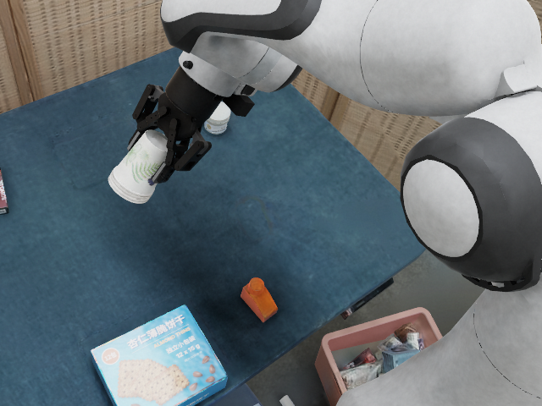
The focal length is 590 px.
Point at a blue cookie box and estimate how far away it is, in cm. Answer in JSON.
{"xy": [178, 354], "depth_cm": 90.2}
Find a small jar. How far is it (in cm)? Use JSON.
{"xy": [221, 126], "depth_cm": 121.2}
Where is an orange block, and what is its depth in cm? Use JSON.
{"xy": [257, 293], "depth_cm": 99.5}
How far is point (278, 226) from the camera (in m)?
1.129
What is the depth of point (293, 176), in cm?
120.3
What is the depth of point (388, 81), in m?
0.465
